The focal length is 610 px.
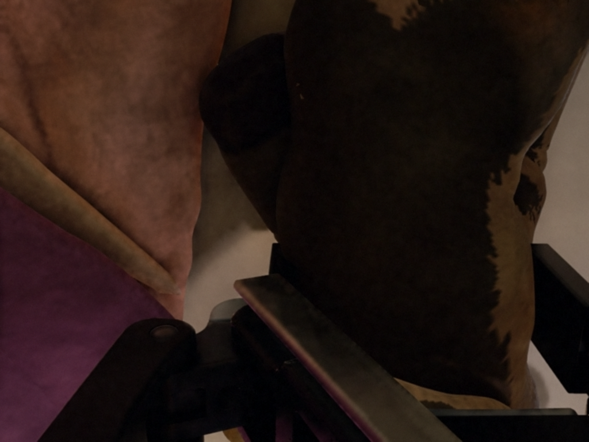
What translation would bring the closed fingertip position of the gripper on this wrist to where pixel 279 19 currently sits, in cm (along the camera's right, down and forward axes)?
(-3.5, -7.3, 0.9)

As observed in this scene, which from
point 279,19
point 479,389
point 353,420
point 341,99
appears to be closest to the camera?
point 353,420

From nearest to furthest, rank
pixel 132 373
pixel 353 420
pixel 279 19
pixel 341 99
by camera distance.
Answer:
pixel 353 420 → pixel 132 373 → pixel 341 99 → pixel 279 19

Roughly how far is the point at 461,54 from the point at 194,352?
77 mm

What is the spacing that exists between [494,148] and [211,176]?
9.6cm

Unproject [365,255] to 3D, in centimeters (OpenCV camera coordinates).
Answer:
(1.5, 0.8, 13.2)

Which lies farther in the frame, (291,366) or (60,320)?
(60,320)

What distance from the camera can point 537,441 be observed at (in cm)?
9.0

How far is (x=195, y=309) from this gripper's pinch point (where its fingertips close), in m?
0.078

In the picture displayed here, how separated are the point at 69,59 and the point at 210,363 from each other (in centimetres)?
8.6

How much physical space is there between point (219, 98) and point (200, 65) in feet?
0.066

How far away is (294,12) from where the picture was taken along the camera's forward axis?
0.418 feet

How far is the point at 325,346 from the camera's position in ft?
0.312

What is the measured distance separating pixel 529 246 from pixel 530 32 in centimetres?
5.8

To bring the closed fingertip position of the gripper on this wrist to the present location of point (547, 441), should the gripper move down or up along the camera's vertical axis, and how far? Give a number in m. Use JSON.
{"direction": "down", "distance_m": 0.019}

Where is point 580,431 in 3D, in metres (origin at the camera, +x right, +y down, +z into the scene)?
(0.043, 0.032, 0.092)

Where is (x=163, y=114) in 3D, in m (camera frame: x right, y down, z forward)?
(-0.035, -0.028, 0.161)

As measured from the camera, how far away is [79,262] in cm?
13.5

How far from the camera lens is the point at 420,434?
0.249ft

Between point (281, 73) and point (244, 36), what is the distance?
1.86 inches

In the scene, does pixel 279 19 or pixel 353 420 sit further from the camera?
pixel 279 19

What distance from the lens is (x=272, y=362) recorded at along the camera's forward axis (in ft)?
0.344

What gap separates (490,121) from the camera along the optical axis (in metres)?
0.122

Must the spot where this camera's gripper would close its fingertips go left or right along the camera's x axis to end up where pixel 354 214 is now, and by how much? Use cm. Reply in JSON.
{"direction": "left", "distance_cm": 1.8}

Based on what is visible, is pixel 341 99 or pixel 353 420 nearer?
pixel 353 420

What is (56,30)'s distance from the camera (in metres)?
0.150

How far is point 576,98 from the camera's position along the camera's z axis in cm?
19.5
